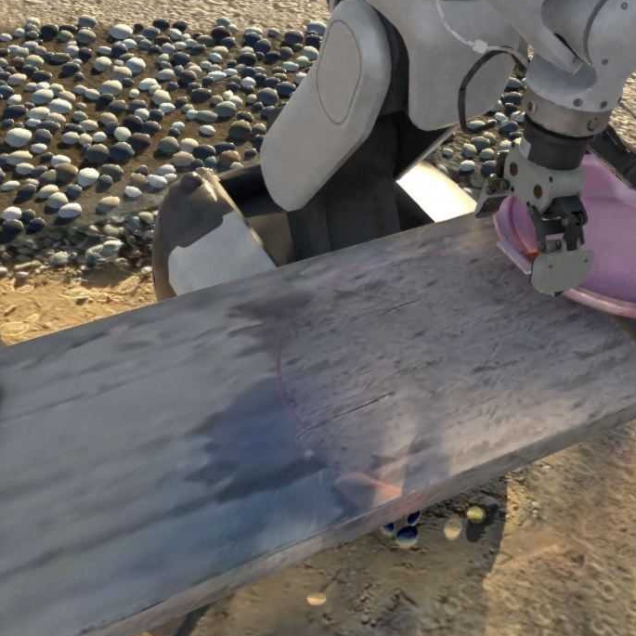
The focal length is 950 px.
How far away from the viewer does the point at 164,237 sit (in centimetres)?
169.5

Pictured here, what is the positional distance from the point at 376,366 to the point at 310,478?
145 millimetres

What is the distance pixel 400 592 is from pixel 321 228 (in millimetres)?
620

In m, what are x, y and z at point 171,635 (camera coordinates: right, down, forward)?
(-0.228, 0.495, 1.497)

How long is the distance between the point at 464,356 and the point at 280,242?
101.3 cm

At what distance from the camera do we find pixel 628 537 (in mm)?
1658

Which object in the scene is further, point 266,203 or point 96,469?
point 266,203

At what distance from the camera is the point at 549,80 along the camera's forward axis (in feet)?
2.520

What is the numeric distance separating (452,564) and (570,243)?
0.929m

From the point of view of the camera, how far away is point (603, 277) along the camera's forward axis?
3.213ft

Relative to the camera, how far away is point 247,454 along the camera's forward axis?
2.594 ft

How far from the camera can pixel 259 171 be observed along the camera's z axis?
6.402 ft

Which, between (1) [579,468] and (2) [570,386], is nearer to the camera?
(2) [570,386]

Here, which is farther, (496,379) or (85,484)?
(496,379)

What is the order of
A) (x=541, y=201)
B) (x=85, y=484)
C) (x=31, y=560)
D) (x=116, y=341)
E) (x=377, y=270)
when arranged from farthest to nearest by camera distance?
(x=377, y=270) > (x=116, y=341) > (x=541, y=201) > (x=85, y=484) > (x=31, y=560)

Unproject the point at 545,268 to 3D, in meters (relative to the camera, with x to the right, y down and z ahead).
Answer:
(0.198, -0.043, 0.819)

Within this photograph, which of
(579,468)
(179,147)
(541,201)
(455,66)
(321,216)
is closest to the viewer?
(541,201)

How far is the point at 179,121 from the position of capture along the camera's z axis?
267.1cm

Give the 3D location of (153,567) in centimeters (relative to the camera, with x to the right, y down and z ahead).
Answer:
(-12.1, 18.4, 70.7)

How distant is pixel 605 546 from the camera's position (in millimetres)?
1643

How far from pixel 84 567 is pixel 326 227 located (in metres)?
0.994

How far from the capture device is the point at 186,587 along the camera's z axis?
0.695 meters

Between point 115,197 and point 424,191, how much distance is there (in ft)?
2.988
